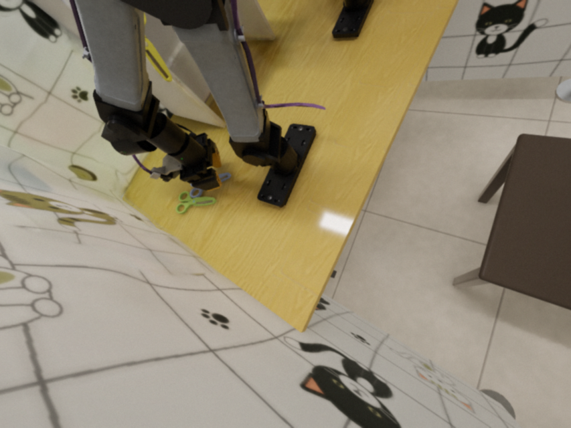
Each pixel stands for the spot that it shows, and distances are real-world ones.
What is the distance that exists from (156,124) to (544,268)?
871 millimetres

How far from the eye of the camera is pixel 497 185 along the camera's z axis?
83.1cm

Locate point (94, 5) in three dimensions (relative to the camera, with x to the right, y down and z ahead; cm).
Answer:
(-18.0, -19.8, 24.6)

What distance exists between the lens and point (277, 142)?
0.484 meters

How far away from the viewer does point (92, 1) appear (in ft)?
0.793

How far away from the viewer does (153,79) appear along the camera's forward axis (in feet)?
2.016

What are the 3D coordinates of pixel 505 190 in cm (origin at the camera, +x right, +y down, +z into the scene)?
(57.7, -6.0, 60.3)

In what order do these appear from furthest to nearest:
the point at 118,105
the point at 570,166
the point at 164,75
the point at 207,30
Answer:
the point at 570,166
the point at 164,75
the point at 118,105
the point at 207,30

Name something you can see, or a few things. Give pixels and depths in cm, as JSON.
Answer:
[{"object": "green scissors", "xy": [195, 200], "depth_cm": 65.3}]

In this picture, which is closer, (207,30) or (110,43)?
(207,30)

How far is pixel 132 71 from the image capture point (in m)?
0.321

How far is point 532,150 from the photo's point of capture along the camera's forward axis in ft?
1.976

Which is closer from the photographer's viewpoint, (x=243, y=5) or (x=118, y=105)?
(x=118, y=105)

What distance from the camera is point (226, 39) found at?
10.41 inches

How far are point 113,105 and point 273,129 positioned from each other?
10.10 inches

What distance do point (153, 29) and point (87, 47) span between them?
0.372m

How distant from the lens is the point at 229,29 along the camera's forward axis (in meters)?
0.268

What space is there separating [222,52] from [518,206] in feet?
2.432
